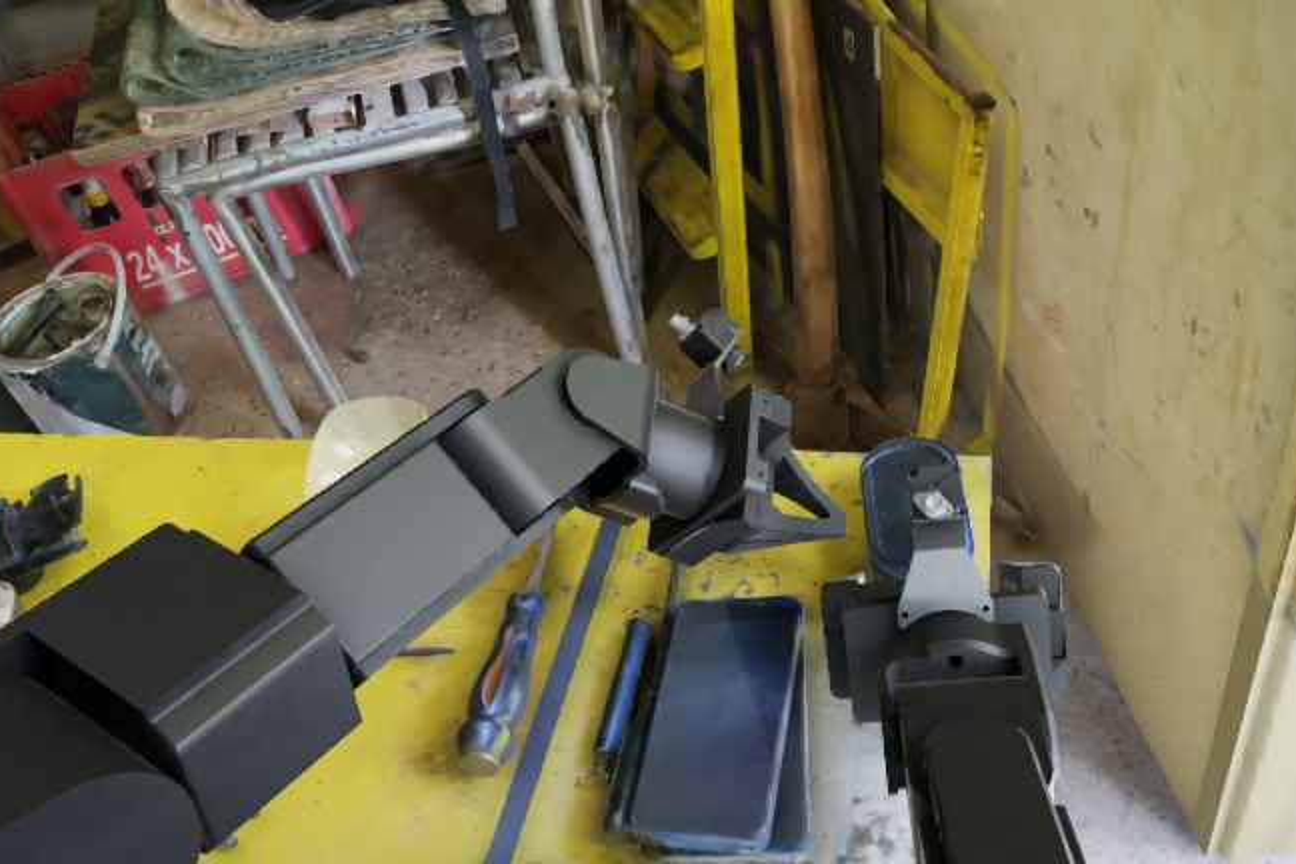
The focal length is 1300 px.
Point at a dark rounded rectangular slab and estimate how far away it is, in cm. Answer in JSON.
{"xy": [745, 675], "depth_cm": 71.0}
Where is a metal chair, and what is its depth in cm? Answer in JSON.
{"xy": [241, 231], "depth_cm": 134.2}
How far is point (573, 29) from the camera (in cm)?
139.3
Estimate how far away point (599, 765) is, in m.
0.711
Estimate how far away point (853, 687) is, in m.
0.669
